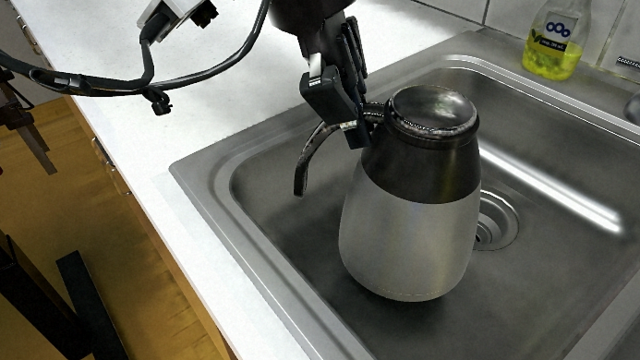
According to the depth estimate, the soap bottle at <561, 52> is 55.4 centimetres from the camera.
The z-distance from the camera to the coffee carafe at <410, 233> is 38.5 centimetres.
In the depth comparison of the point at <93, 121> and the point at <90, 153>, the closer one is the point at <93, 121>.
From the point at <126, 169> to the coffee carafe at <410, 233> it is 32.9 centimetres.
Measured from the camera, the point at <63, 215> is 164.2 centimetres away.
